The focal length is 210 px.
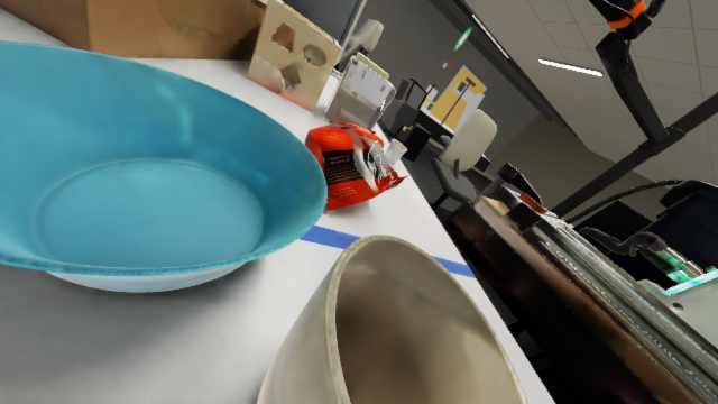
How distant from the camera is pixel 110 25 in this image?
228 mm

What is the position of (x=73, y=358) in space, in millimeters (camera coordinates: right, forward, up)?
(-122, 90, -67)

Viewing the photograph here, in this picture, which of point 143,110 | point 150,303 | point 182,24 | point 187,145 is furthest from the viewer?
point 182,24

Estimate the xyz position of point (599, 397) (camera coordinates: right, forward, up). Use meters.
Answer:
(0.308, 0.272, -0.251)

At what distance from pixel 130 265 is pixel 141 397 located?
0.219 feet

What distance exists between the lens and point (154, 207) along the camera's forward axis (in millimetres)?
150

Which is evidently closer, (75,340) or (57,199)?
(75,340)

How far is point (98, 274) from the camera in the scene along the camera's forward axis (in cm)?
6.3

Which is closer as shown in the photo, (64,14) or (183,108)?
(183,108)

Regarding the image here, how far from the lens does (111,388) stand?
0.090 meters

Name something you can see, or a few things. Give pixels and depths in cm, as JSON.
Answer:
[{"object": "office chair", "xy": [444, 177], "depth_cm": 169.5}, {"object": "wooden shape sorter cube", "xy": [283, 60], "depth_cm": 41.2}, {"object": "blue bowl", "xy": [165, 175], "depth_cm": 17.2}, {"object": "red snack bag", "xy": [352, 172], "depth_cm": 26.8}, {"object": "small tapered container", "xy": [395, 149], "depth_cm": 50.2}]

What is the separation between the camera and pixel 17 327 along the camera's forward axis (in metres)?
0.089

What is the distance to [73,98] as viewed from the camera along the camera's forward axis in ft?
0.418

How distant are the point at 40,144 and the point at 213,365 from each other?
6.16 inches

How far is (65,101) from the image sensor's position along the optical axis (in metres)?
0.125

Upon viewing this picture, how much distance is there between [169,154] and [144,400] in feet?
0.560

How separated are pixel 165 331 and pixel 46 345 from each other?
0.038 m

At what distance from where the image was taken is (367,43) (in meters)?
1.488
